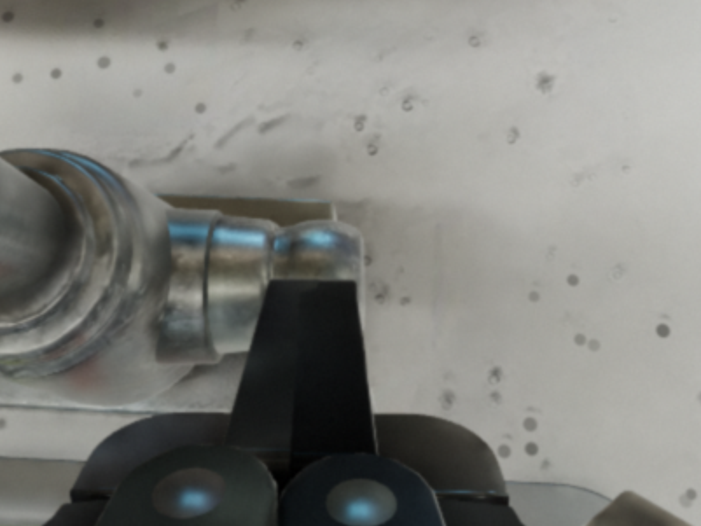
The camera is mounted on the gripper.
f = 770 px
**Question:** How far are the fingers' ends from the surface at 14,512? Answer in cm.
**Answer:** 11.8

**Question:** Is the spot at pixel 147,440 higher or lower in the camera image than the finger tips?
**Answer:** lower

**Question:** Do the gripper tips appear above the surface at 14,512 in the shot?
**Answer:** yes

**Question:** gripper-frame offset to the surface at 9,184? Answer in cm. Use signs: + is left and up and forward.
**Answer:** [3.9, 2.2, 0.6]

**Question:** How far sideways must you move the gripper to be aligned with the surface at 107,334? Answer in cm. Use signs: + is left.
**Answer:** 3.4

